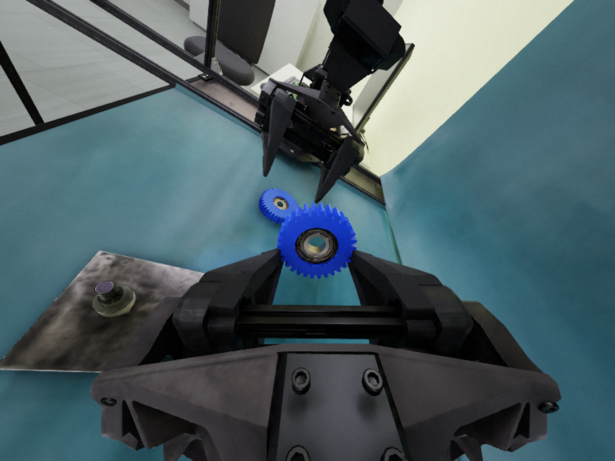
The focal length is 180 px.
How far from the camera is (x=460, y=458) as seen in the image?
0.276 m

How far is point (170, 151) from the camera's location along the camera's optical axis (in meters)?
0.335

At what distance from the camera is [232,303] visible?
7.4 centimetres

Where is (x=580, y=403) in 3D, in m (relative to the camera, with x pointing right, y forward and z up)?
(0.336, 0.222, -0.213)

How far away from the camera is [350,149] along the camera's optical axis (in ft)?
0.763

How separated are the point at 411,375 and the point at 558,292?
1.354ft

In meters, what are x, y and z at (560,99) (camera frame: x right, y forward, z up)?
(0.494, 0.353, 0.255)

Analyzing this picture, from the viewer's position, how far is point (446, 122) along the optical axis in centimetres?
58.8

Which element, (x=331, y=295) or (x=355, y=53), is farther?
(x=331, y=295)

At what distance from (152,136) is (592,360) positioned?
2.406 feet

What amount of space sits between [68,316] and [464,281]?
577mm

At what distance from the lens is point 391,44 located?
18.4cm

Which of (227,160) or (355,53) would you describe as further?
(227,160)

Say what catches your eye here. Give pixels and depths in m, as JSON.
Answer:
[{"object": "spacer collar", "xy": [95, 306], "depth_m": 0.149}]

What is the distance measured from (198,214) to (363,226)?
1.345 feet

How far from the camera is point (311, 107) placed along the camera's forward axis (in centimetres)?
23.4

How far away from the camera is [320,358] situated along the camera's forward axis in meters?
0.050

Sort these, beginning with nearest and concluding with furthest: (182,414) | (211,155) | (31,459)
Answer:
(182,414), (31,459), (211,155)
